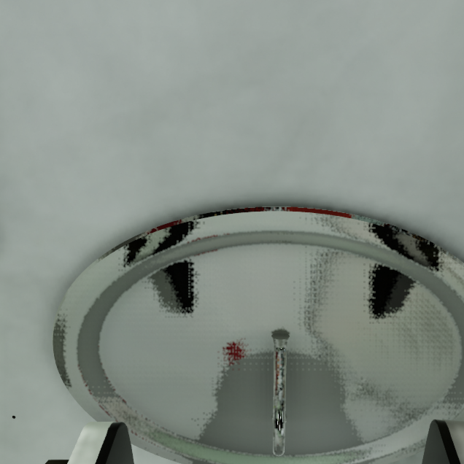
left or right of the gripper, the spot at (194, 160)? Left, as far as I can tell.
Shift the hand to face the spot at (427, 157): how much over and up or down? The offset is 0.9 in right and 2.2 in up.
If the hand keeps moving straight where it points, how far until the fingertips are level with the spot at (194, 160)? Approximately 0.3 in.
For the spot at (194, 160), give the up-or-down offset from the gripper's boresight in the wrist image. 2.2 in up relative to the gripper axis.
